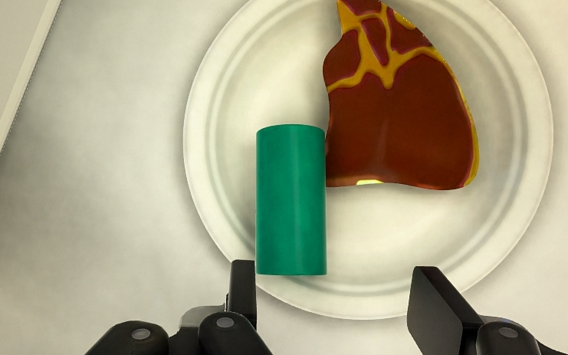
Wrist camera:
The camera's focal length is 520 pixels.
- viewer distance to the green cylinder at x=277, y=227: 0.201 metres
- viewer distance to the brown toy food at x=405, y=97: 0.218 metres
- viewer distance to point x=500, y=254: 0.217 metres
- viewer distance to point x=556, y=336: 0.233 metres
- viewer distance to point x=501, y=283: 0.234 metres
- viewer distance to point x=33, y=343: 0.249 metres
